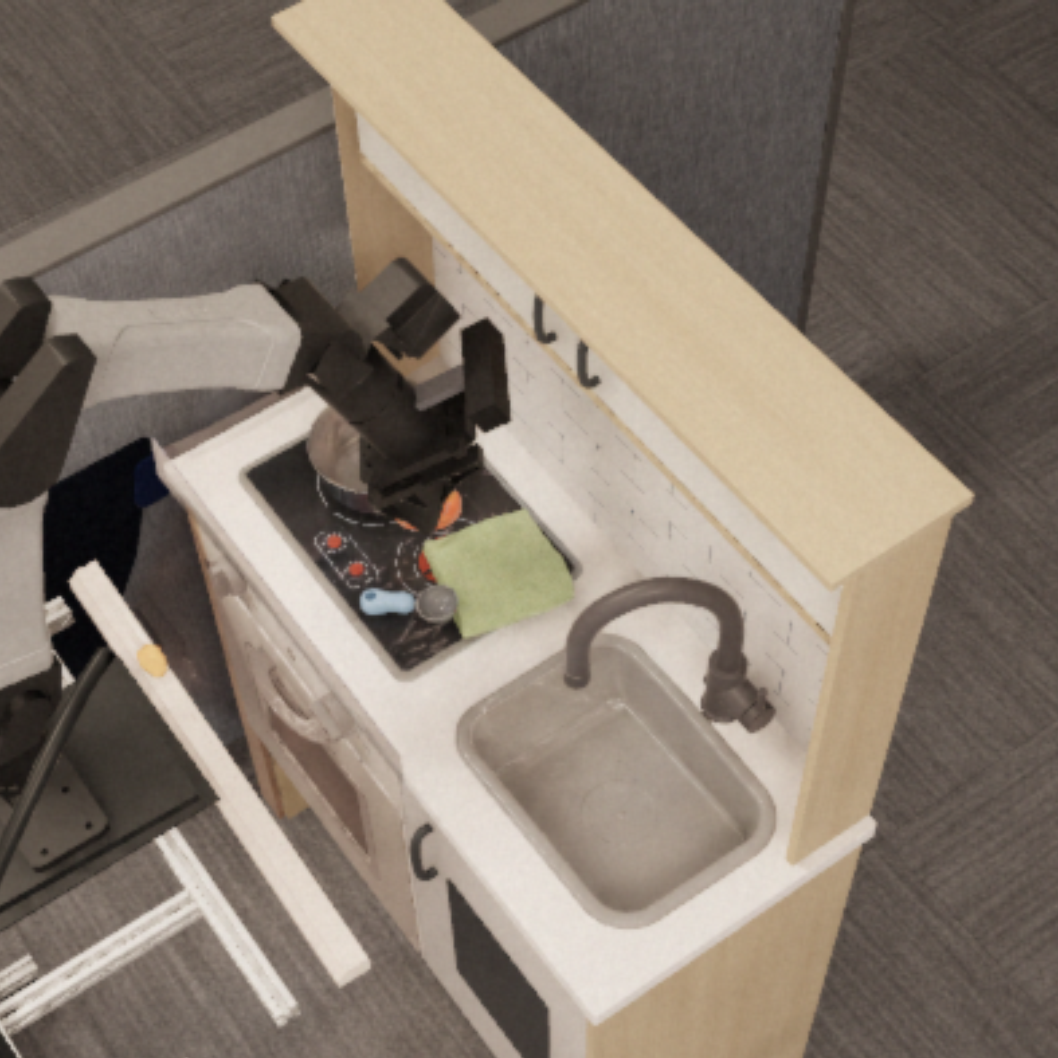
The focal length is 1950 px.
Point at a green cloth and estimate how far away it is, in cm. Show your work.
Pixel: (530, 570)
Opposite edges: (454, 588), (558, 550)
Apparent size = √((558 − 454)² + (588 − 550)²) = 111 px
Actual size ≈ 9.8 cm
Distance = focal length × actual size / apparent size = 1950 × 9.8 / 111 = 172.2 cm
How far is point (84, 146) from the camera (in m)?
2.940
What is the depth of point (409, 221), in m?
1.671
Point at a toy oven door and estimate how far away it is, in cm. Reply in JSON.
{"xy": [280, 710], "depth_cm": 180.5}
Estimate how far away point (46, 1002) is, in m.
1.519
